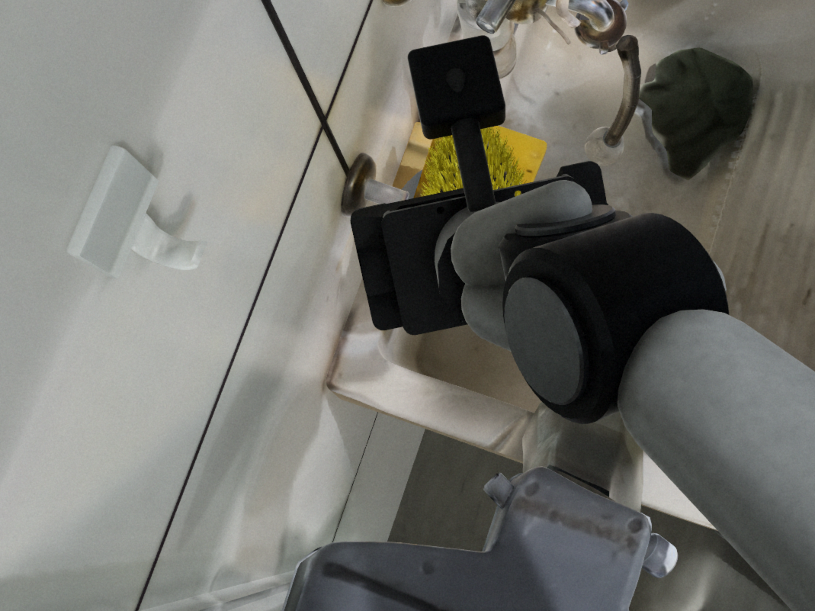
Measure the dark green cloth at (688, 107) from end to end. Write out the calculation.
True size ≈ 10.5 cm
Edge pixels: (656, 137), (736, 64)
Apparent size = √((736 − 656)² + (137 − 64)²) = 108 px
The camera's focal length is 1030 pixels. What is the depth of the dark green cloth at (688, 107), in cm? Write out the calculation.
Depth = focal length × true size ÷ apparent size = 1030 × 10.5 ÷ 108 = 100.1 cm
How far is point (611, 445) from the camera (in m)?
0.687
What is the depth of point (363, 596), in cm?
51.9
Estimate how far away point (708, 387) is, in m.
0.309
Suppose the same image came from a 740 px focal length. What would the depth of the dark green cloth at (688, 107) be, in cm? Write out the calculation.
Depth = focal length × true size ÷ apparent size = 740 × 10.5 ÷ 108 = 71.9 cm
